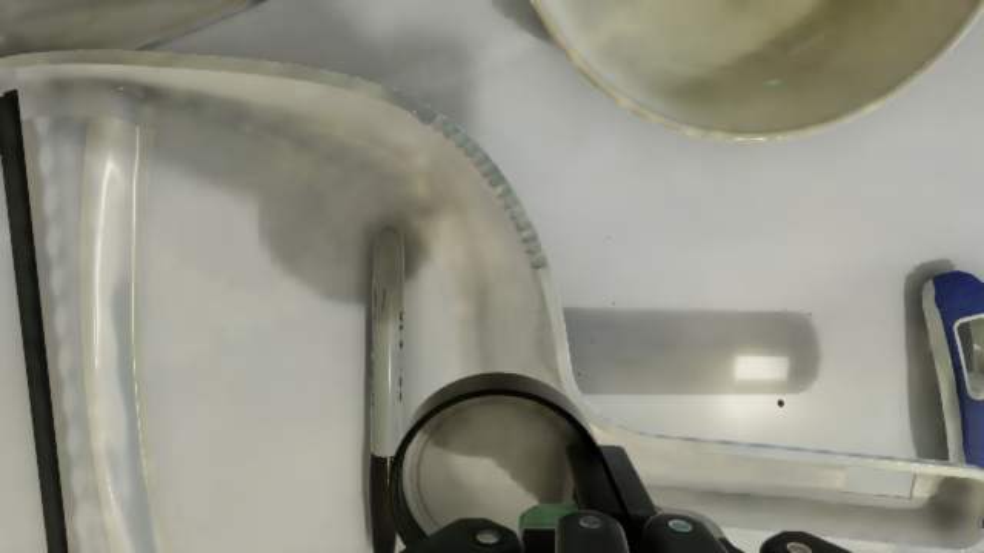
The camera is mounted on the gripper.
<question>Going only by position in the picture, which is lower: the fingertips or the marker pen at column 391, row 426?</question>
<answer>the fingertips</answer>
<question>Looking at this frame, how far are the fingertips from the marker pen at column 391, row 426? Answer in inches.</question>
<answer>~4.4 inches</answer>
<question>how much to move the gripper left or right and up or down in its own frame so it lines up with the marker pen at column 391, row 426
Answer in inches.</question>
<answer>left by 2.4 inches and down by 0.8 inches</answer>
